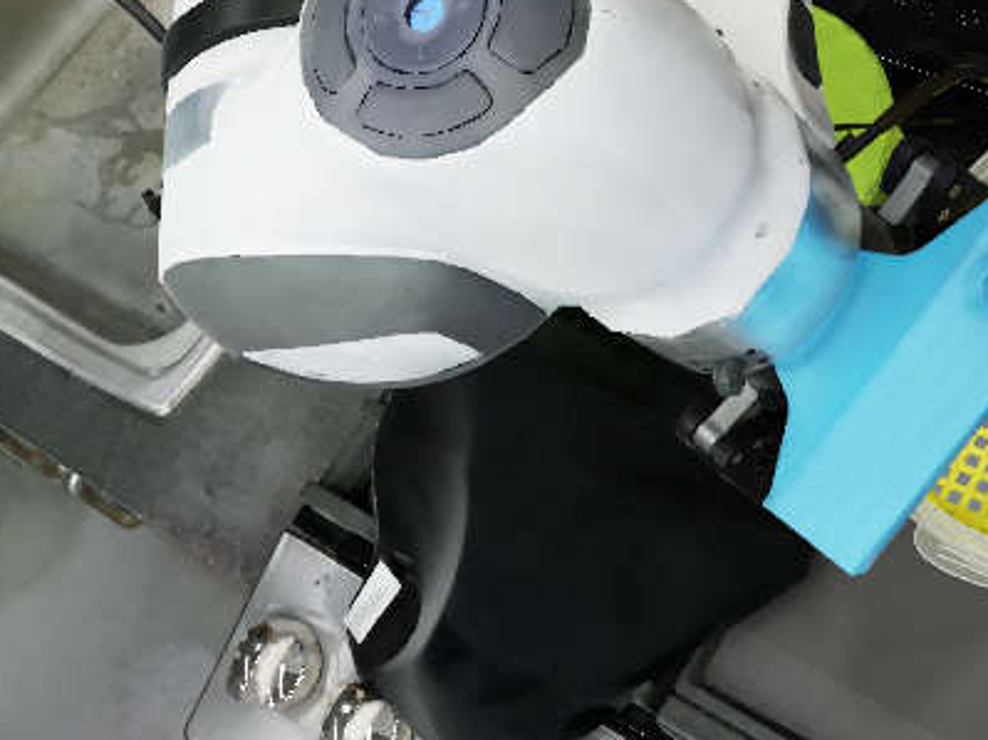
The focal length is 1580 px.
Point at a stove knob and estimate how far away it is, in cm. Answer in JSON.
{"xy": [283, 666], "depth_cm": 86.9}
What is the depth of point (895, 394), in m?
0.476
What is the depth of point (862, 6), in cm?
95.0
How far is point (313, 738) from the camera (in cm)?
87.5
